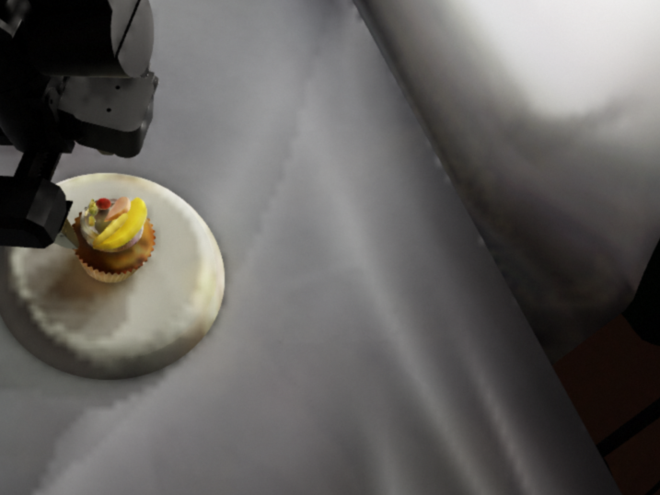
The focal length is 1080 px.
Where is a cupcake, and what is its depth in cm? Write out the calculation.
Pixel: (100, 248)
Edge pixels: (113, 198), (113, 282)
Apparent span = 282 - 198 = 84 px
True span ≈ 6.9 cm
Depth = focal length * true span / apparent span = 1080 * 6.9 / 84 = 88.7 cm
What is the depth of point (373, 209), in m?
1.012
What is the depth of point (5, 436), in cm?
83.5
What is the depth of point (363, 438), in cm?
89.1
